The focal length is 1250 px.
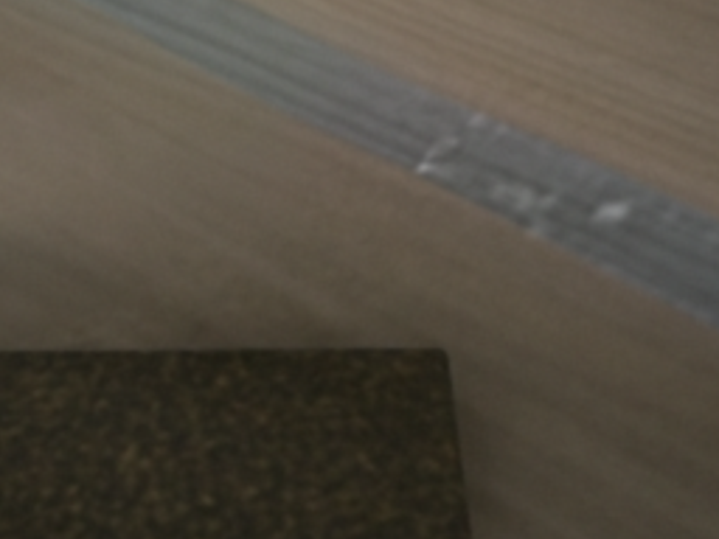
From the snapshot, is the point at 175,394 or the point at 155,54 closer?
the point at 175,394

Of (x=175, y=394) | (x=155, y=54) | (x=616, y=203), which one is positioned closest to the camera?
(x=175, y=394)

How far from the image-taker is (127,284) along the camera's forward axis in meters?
0.210

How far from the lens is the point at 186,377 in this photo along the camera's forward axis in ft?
0.587

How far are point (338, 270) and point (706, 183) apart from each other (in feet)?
0.234

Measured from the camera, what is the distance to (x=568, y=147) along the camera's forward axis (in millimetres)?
240

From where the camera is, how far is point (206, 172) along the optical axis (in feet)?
0.757

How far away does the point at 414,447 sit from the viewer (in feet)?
0.566

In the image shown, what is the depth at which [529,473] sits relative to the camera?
0.188 meters

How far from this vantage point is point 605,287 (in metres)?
0.215

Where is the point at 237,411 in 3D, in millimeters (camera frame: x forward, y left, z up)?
(175, 17, -20)

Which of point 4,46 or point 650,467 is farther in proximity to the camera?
point 4,46

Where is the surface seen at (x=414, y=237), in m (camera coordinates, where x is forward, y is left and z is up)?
(0.221, -0.010, 0.006)

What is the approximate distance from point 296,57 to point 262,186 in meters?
0.040

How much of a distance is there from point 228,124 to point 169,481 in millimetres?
93

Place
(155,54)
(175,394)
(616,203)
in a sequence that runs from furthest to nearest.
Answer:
(155,54), (616,203), (175,394)

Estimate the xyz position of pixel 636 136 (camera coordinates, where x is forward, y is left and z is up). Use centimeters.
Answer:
(24.3, -5.3, 2.5)

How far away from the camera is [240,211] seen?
0.224 m

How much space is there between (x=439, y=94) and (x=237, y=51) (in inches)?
1.69

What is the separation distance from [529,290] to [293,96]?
6.6cm

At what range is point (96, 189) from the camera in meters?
0.226

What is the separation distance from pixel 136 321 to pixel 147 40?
0.258ft
